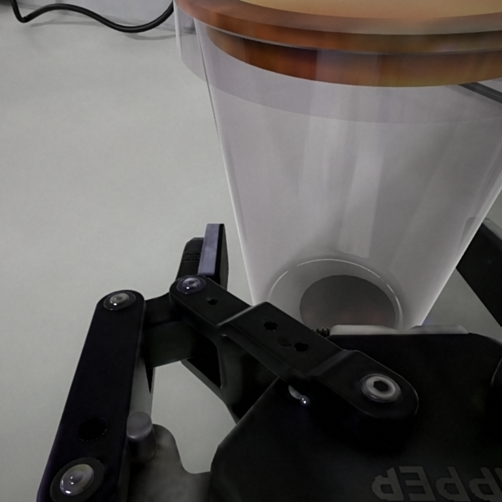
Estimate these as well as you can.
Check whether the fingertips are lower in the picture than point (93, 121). Yep.
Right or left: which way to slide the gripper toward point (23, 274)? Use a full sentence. Horizontally, point (23, 274) is offset from the gripper to the left.
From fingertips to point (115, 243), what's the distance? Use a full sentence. Point (115, 243) sits 0.128 meters from the gripper's fingertips.
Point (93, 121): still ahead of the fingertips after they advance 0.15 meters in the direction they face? yep
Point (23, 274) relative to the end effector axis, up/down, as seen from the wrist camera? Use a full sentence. The TCP, moving up or down in the tool frame to center on point (23, 274), needs to go 0.044 meters down.
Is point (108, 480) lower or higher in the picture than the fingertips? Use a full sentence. Point (108, 480) is lower in the picture.
